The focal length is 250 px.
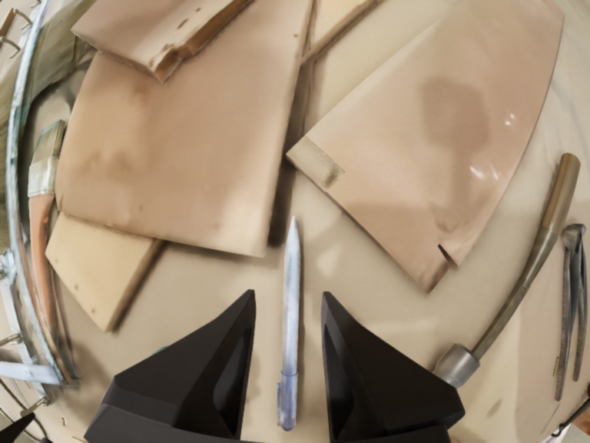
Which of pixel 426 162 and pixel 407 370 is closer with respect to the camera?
pixel 407 370

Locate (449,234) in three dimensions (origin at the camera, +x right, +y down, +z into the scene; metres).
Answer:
(0.093, 0.008, 0.134)

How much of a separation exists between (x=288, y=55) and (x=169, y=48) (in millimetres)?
78

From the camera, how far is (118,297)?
137mm

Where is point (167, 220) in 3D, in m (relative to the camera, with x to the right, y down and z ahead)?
(-0.071, -0.001, 0.130)

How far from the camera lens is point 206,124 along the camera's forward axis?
0.13 metres

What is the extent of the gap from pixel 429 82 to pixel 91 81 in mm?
252

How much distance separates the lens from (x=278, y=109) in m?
0.13

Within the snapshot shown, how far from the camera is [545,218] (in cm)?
13.2

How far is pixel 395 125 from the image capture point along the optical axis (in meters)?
0.14

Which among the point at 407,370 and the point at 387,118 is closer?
the point at 407,370

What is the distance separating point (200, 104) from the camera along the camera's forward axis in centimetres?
13.2

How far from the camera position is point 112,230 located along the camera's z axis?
0.454 ft

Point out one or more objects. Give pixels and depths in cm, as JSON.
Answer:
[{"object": "brown board", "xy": [227, 146], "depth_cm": 13.1}]

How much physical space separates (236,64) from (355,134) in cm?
8.4

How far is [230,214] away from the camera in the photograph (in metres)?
0.13

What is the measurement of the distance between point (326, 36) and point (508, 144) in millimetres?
153
